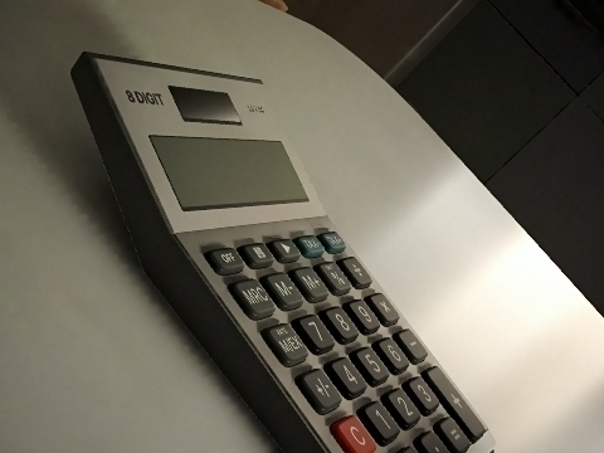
depth of the calculator at (327,390): 26.4 cm
distance camera to the surface at (130,52): 37.6 cm
depth reading for the surface at (466,322): 42.9 cm
depth of the surface at (476,452): 31.5 cm
the surface at (334,188) range from camera: 43.1 cm
the surface at (286,442) observed depth: 25.3 cm
estimated depth of the surface at (535,447): 38.3 cm
the surface at (458,165) range from camera: 63.0 cm
